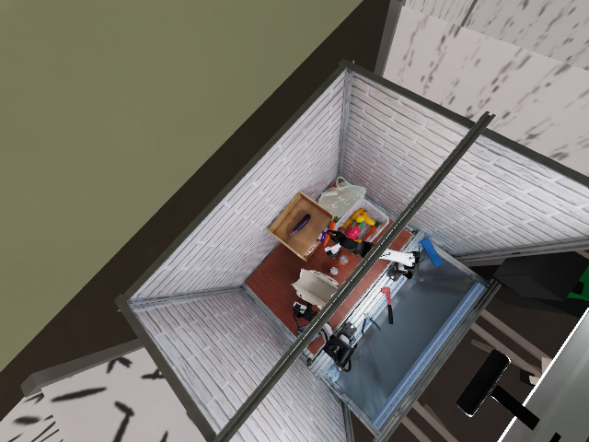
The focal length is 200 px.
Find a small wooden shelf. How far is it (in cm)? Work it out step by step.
Location: (314, 231)
Endpoints: (286, 246), (318, 203)
Size in the image = sqrt((318 - 286)**2 + (246 - 203)**2) = 54 px
True size ~ 32.4 cm
Distance = focal length * true size / size in the image = 200 * 32.4 / 54 = 120.0 cm
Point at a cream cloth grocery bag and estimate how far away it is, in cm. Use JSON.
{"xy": [316, 285], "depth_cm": 148.3}
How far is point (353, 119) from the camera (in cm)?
103.7
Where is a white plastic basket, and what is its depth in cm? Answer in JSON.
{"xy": [381, 223], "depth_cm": 149.1}
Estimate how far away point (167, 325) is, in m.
0.762
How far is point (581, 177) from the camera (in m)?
0.570
